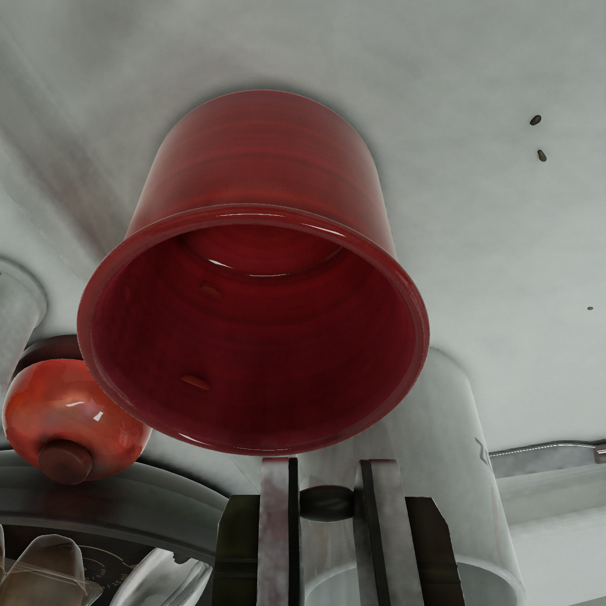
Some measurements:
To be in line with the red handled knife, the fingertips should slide 119 millimeters to the right.
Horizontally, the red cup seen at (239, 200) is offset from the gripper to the left.
